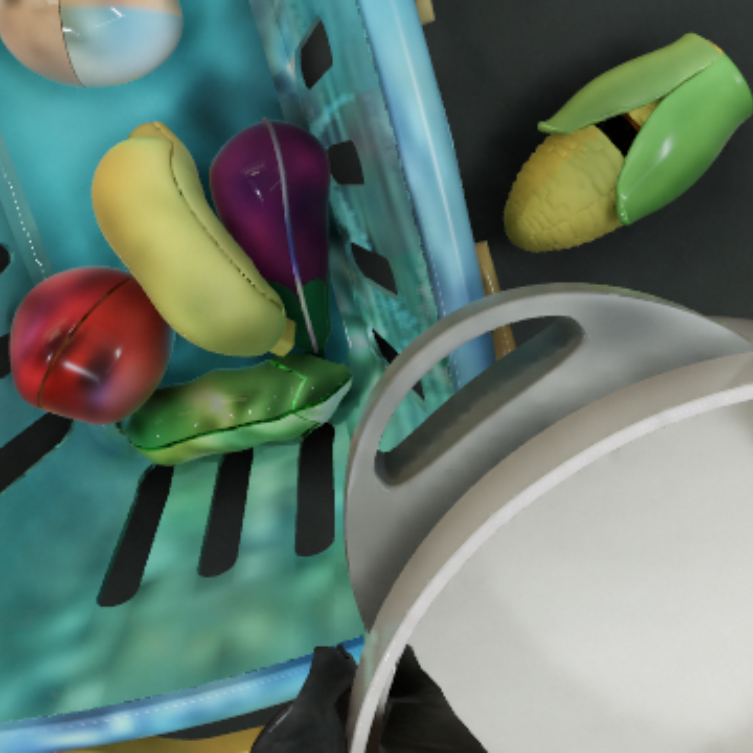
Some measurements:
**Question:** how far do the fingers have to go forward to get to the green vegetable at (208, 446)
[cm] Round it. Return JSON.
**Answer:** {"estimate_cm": 15}

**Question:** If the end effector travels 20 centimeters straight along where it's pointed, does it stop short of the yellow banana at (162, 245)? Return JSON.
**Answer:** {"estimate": false}

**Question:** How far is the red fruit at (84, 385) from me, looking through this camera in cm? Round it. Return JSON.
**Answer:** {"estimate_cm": 26}

